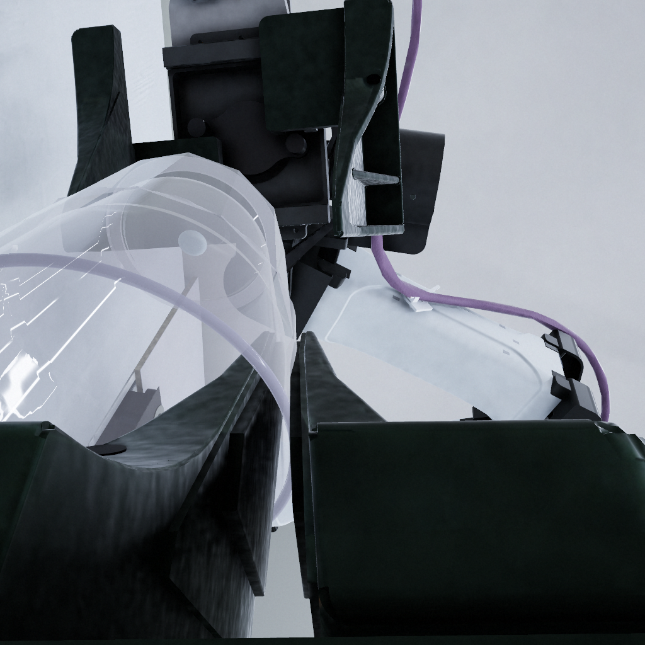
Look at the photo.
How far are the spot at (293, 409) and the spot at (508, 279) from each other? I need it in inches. Around 29.8 inches
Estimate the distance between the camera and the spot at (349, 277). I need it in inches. Around 15.7 inches
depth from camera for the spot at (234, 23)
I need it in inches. Around 11.6 inches
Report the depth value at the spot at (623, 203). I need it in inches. Around 29.6 inches
